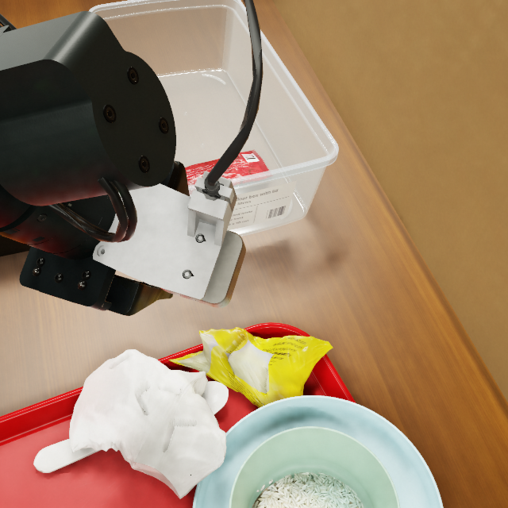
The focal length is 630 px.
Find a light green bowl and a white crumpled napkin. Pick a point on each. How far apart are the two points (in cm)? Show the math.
Light green bowl: at (368, 482), depth ≈ 47.5 cm
White crumpled napkin: at (159, 398), depth ≈ 49.9 cm
Gap in the image plane ≈ 17.2 cm
Depth gap = 49.9 - 47.5 = 2.4 cm
Straight-line distance = sqrt(gap in the image plane^2 + depth gap^2) = sqrt(17.2^2 + 2.4^2) = 17.4 cm
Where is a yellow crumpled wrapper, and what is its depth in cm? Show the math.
Location: (226, 359)
Edge pixels: (177, 358), (309, 375)
Apparent span = sqrt((309 - 177)^2 + (375 - 358)^2) = 133 px
Physical span ≈ 11.4 cm
Distance = focal length * physical span / apparent span = 630 * 11.4 / 133 = 54.0 cm
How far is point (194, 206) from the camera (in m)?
0.32
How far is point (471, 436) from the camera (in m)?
0.55
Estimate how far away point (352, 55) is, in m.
0.75
